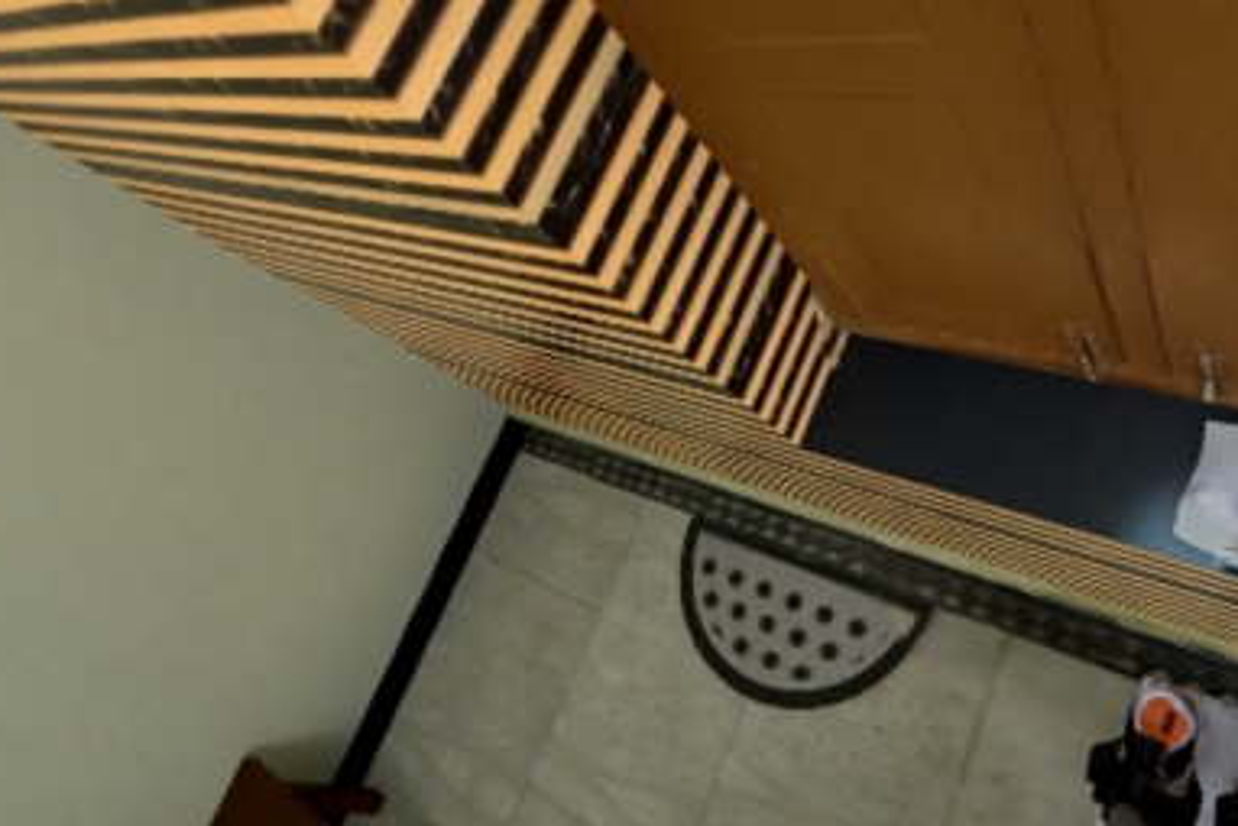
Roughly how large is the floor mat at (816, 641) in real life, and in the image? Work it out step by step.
Physical size ≈ 54.0 cm
Edges: (680, 591), (892, 670)
Apparent size = √((892 − 680)² + (670 − 591)²) = 226 px
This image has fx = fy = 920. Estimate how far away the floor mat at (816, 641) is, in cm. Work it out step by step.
Depth = focal length × physical size ÷ apparent size = 920 × 54.0 ÷ 226 = 219.8 cm
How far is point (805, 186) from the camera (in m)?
1.079
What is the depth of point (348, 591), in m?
2.402
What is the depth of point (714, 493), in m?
2.320
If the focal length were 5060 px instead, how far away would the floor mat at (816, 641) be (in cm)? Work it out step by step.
Depth = focal length × physical size ÷ apparent size = 5060 × 54.0 ÷ 226 = 1209.0 cm
